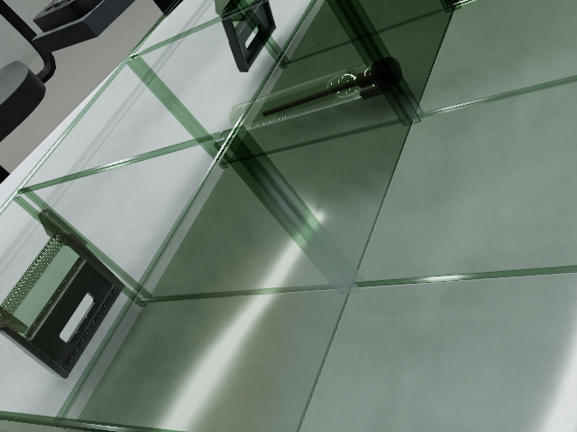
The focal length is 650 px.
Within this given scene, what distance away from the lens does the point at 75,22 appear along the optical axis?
1.305 feet

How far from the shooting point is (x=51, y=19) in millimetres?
418

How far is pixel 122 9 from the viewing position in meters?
0.402

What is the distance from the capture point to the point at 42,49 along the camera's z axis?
44.7cm

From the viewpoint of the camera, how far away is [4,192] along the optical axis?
295 mm

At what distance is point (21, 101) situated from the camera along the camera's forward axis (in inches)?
55.90
